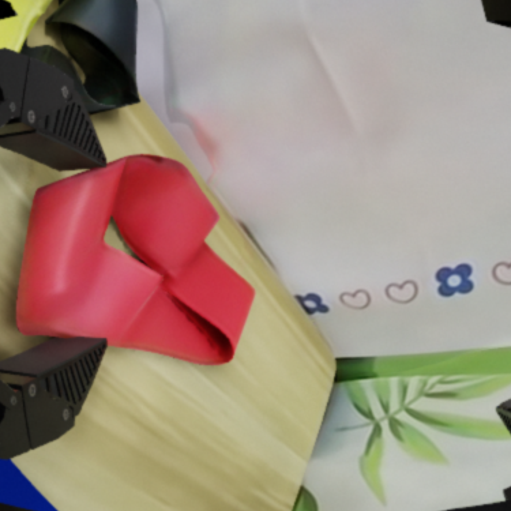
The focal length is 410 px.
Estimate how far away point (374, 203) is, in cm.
27.1
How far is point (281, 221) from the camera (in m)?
0.314
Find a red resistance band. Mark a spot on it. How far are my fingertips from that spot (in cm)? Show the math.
Where the fingertips would meet: pixel (90, 253), depth: about 19.9 cm
Red resistance band: pixel (195, 322), depth: about 26.4 cm
Forward = object depth - fingertip depth = 26.4 - 19.9 = 6.5 cm
Right of the fingertips: about 4.6 cm
Down from the fingertips: about 4.5 cm
Straight-line distance = sqrt(forward^2 + right^2 + down^2) = sqrt(6.5^2 + 4.6^2 + 4.5^2) = 9.1 cm
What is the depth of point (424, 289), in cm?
31.6
